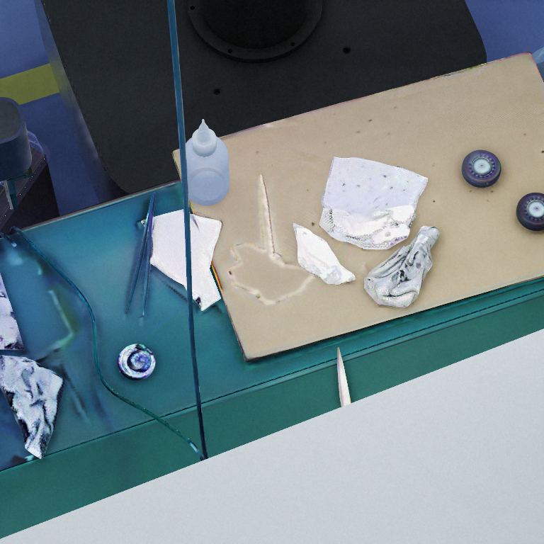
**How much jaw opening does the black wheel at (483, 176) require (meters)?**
0.04 metres

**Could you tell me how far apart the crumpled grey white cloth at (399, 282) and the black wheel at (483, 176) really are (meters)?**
0.16 metres

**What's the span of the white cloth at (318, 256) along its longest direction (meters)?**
0.07 metres

